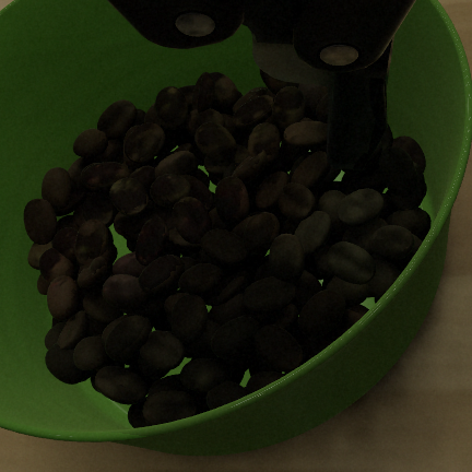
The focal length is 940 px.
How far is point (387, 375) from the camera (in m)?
0.20
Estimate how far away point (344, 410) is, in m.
0.19
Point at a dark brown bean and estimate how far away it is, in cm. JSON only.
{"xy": [158, 344], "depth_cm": 19.2}
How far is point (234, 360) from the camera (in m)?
0.19
